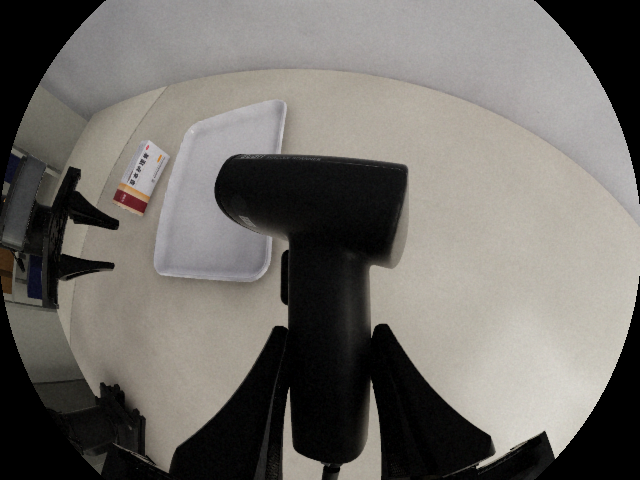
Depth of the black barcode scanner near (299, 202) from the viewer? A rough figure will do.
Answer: around 8 cm
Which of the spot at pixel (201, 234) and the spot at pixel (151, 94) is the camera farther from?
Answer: the spot at pixel (151, 94)
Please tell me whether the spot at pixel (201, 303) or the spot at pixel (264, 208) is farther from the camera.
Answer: the spot at pixel (201, 303)
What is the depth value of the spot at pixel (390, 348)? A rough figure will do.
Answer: around 8 cm
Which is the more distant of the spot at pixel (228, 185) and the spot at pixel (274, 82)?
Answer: the spot at pixel (274, 82)
